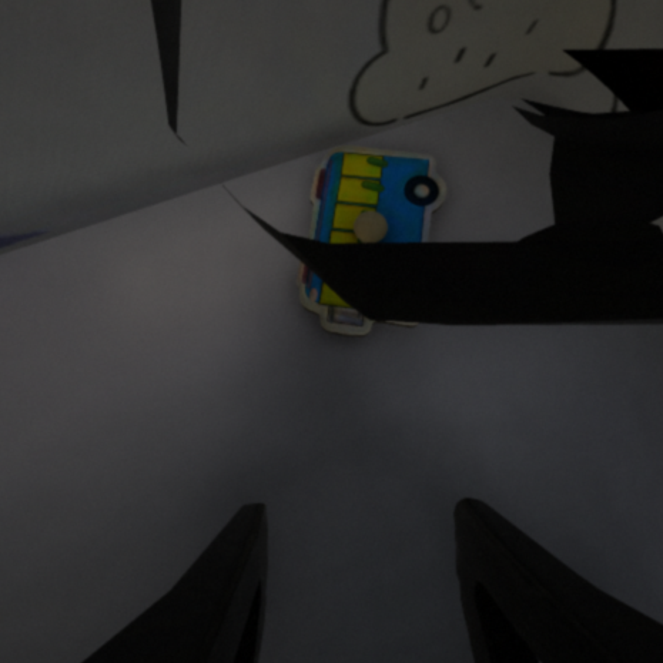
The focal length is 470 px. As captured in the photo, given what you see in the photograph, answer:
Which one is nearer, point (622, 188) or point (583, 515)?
point (622, 188)

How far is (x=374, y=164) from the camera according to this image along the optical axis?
196mm

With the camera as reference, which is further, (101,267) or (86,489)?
(101,267)

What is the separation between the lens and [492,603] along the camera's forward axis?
0.294ft

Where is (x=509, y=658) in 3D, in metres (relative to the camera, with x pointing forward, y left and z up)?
(0.084, -0.030, -0.055)

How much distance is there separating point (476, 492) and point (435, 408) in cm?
3.1

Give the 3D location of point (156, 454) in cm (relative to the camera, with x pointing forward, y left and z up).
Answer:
(16.8, 6.3, -4.3)

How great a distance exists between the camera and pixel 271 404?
6.82 inches

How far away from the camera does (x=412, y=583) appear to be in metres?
0.16

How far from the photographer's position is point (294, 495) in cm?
16.6

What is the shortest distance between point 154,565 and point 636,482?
16.6 centimetres

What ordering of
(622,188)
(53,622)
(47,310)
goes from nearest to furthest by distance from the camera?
(622,188)
(53,622)
(47,310)

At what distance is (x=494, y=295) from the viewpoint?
19 millimetres

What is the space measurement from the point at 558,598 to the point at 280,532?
4.46 inches

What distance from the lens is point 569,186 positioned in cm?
1.7

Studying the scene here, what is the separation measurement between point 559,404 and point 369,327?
0.240 ft

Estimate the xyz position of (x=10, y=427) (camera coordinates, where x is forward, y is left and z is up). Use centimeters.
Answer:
(17.0, 11.7, -3.5)

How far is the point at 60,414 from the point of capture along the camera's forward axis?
0.562 feet

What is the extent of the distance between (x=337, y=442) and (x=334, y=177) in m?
0.11

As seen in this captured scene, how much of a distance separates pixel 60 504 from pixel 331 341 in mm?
111

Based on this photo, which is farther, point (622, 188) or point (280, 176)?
point (280, 176)

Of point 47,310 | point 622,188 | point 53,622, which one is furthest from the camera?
point 47,310

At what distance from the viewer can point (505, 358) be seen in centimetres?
17.8
